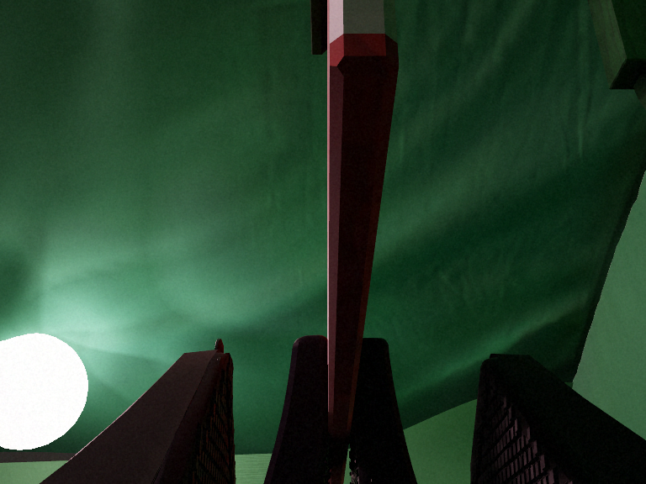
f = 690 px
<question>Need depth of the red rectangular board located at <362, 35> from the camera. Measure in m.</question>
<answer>0.040 metres.</answer>
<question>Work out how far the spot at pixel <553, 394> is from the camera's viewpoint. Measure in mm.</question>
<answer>70 millimetres.</answer>
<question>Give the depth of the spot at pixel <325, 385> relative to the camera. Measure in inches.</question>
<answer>4.9 inches.</answer>
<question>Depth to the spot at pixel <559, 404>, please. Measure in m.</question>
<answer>0.068 metres.</answer>
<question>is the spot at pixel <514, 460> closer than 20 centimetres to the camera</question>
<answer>Yes.</answer>
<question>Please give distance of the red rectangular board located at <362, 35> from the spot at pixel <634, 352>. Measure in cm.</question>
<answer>69.6 centimetres.</answer>
